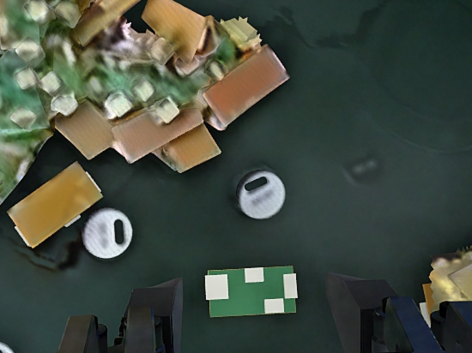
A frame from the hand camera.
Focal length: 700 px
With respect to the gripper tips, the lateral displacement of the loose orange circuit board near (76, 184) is 6.0 cm left.
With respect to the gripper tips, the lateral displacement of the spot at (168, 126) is 2.9 cm left.
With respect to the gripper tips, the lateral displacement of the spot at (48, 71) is 6.8 cm left.
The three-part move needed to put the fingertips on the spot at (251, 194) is 0.0 cm left, 2.7 cm up and 1.2 cm forward.
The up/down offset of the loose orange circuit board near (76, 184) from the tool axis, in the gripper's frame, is 3.1 cm up.
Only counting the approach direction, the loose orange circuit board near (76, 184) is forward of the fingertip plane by 1.0 cm.
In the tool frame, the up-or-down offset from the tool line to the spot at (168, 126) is 5.1 cm up.
